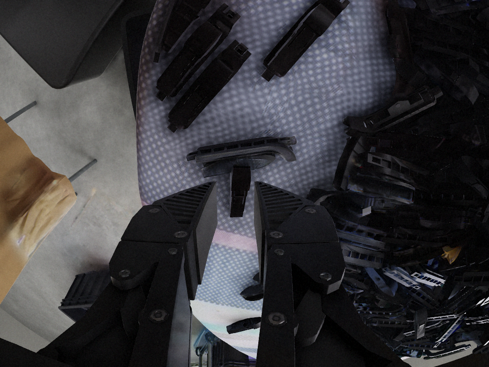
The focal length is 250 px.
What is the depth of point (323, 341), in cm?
4.3
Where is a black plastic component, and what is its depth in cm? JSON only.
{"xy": [371, 125], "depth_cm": 15.8}
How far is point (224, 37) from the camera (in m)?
0.14
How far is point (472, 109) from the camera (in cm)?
11.6
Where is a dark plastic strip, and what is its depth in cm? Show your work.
Position in the image: (249, 145)
Opposite edges: (193, 151), (292, 149)
Size in pixels = sqrt((292 - 193)^2 + (151 - 149)^2) = 99 px
True size: about 7.0 cm
Distance from the camera = focal length * true size / size in pixels = 250 * 7.0 / 99 = 17.7 cm
